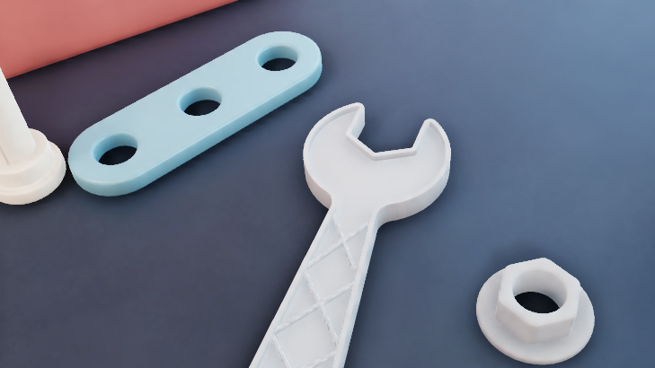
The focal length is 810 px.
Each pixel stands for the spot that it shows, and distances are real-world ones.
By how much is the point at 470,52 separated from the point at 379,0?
50 millimetres

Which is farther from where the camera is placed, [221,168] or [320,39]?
[320,39]

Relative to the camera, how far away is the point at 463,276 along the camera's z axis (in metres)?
0.241

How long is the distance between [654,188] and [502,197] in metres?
0.049

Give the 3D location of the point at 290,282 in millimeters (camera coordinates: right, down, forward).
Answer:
(-11, 30, 244)

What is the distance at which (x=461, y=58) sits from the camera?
309 millimetres

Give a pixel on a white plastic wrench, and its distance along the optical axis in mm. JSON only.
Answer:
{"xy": [320, 339], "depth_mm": 223}

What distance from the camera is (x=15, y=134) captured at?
0.257m

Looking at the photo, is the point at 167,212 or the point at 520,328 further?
the point at 167,212

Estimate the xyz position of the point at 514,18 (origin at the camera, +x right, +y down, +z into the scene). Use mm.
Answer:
(75, -66, 323)

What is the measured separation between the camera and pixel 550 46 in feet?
1.018

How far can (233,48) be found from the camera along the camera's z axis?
32.2 centimetres

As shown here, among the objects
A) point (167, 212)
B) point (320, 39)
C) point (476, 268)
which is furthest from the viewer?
point (320, 39)

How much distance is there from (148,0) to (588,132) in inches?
6.89

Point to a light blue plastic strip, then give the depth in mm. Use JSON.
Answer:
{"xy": [257, 93], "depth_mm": 290}

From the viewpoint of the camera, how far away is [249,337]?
23.2 centimetres

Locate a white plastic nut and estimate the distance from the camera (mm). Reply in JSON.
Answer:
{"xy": [515, 324], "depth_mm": 220}

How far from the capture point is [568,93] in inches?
11.49

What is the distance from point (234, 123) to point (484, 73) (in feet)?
0.313

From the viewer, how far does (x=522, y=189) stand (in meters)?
0.263
